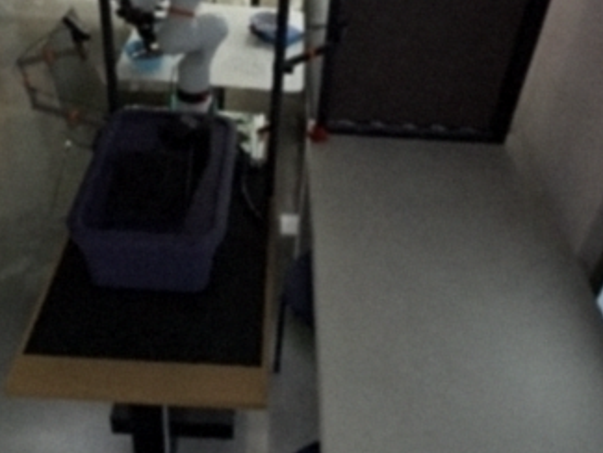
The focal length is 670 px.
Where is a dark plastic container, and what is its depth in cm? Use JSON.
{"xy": [88, 229], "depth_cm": 166.6}
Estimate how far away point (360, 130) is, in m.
2.29
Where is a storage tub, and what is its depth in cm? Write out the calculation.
Position in the image: (184, 270)
Endpoints: (87, 265), (211, 266)
Size in the image = sqrt((211 - 87)^2 + (266 - 265)^2) = 124 px
Physical size ≈ 32.1 cm
Depth = focal length * physical size / size in the image = 670 * 32.1 / 124 = 173.4 cm
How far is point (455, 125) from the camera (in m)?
2.30
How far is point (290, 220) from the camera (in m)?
3.18
